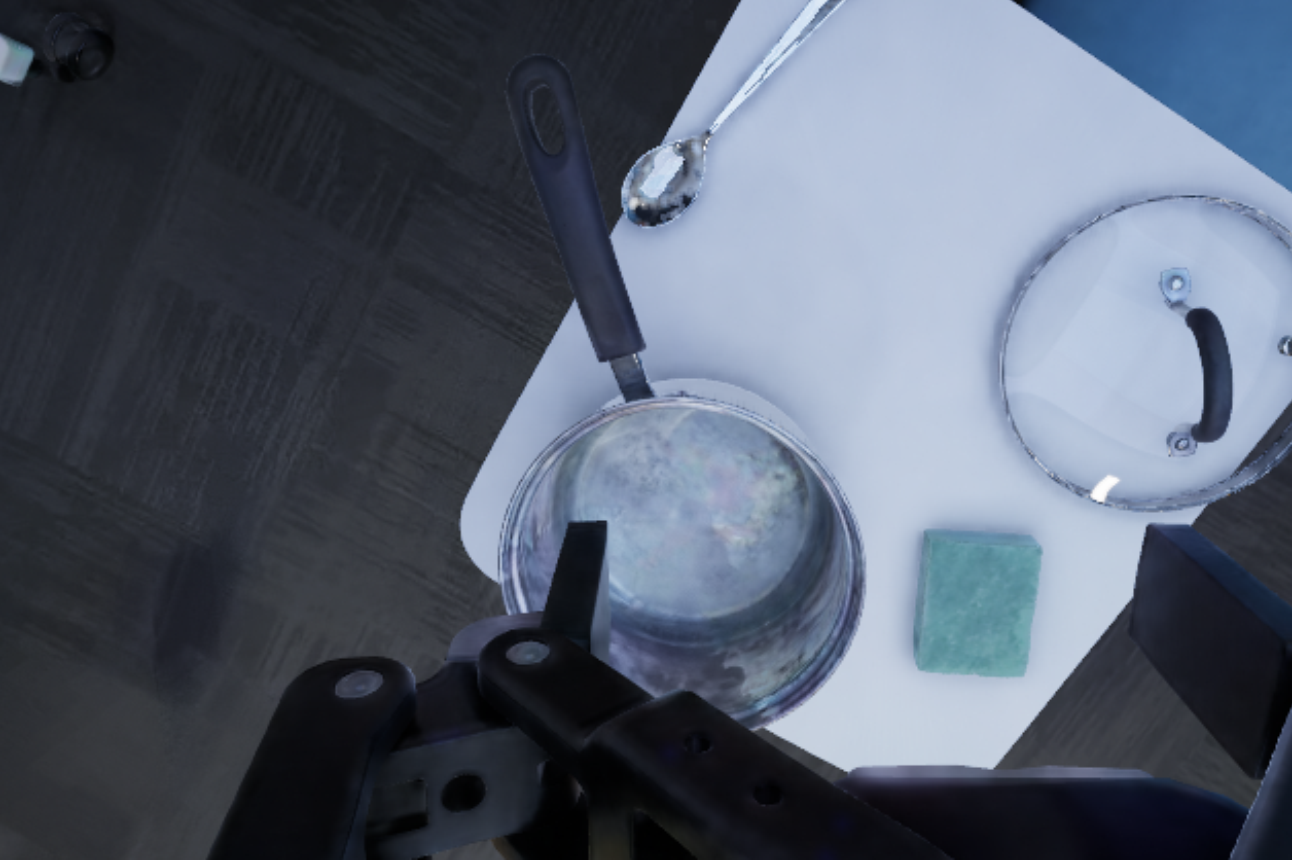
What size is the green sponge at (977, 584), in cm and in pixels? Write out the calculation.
Physical span ~ 8.3 cm
Edges: (968, 674), (984, 531)
Apparent span = sqrt((984 - 968)**2 + (674 - 531)**2) = 144 px
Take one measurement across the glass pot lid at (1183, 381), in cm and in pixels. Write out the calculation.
Physical span ~ 16.6 cm
Edges: (1100, 215), (1238, 490)
Apparent span = sqrt((1238 - 1100)**2 + (490 - 215)**2) = 308 px
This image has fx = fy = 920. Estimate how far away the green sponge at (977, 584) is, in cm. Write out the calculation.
Distance from the camera = focal length * physical span / apparent span = 920 * 8.3 / 144 = 53.0 cm
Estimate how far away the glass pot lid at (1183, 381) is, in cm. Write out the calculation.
Distance from the camera = focal length * physical span / apparent span = 920 * 16.6 / 308 = 49.6 cm
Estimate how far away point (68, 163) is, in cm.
115.4
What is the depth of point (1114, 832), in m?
0.084
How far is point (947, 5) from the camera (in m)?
0.461
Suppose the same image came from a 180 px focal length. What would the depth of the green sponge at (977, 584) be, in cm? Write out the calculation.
Distance from the camera = focal length * physical span / apparent span = 180 * 8.3 / 144 = 10.4 cm
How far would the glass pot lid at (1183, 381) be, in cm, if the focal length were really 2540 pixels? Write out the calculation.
Distance from the camera = focal length * physical span / apparent span = 2540 * 16.6 / 308 = 136.9 cm
